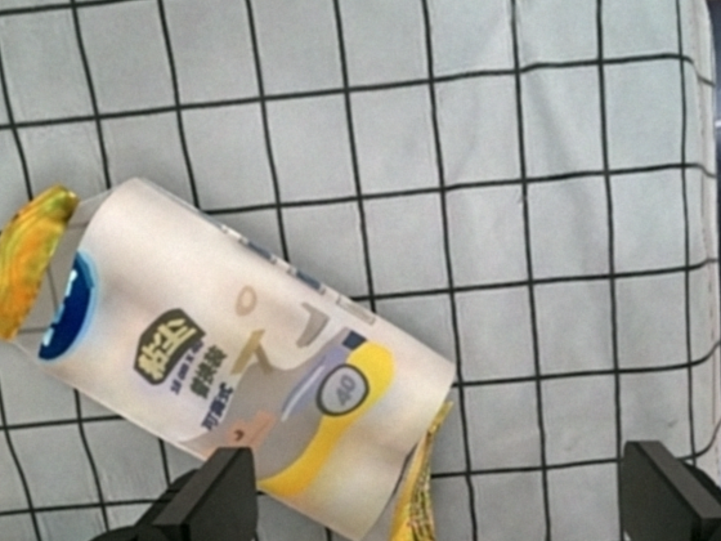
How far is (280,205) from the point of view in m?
0.29

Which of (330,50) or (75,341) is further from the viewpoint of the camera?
(330,50)

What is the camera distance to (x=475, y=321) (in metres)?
0.29

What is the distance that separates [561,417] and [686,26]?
18.9 centimetres

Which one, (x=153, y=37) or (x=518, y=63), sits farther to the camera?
(x=153, y=37)

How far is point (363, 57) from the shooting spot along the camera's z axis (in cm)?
28.2

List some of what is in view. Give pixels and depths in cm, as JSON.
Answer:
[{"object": "white package", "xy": [331, 398], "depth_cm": 25.3}]

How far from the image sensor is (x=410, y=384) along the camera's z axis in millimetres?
250

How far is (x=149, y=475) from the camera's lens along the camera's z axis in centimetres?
31.5

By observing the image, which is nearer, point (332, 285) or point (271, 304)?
point (271, 304)

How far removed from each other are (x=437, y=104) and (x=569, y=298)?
108 millimetres

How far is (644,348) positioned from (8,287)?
0.936ft

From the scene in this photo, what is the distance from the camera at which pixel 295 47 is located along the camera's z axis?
285mm

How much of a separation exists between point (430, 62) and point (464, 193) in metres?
0.06

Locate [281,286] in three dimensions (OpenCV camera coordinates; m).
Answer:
(-0.030, 0.008, 0.258)

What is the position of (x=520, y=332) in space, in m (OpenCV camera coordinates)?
(0.080, 0.031, 0.286)

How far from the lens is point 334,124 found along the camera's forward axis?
28.5 cm

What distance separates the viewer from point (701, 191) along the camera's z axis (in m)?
0.29
